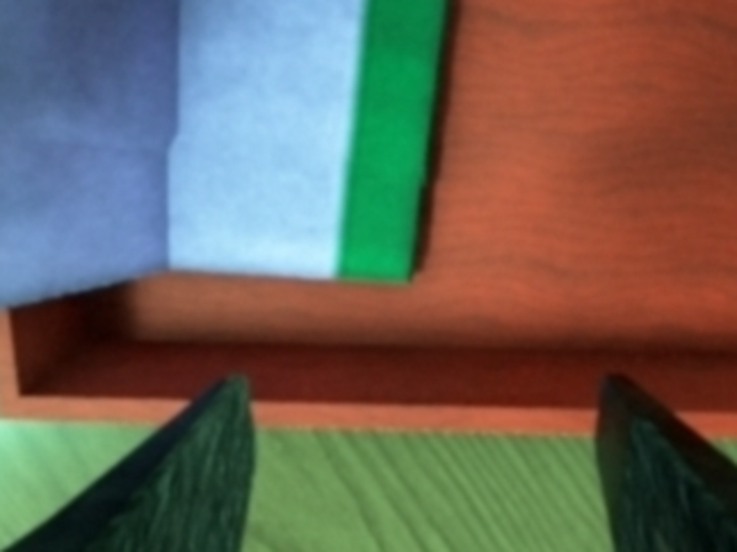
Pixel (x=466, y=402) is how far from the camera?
Maybe 19.4cm.
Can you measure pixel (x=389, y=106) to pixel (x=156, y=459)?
Approximately 13.6cm.
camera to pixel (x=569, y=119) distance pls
About 18.9cm from the camera.
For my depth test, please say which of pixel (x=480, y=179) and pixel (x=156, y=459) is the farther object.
The farther one is pixel (x=480, y=179).
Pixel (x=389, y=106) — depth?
18.6cm, roughly.
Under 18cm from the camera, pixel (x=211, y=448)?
yes
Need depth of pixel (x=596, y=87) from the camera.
Roughly 18.5cm from the viewpoint.
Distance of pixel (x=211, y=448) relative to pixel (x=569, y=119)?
Straight line: 15.2cm.
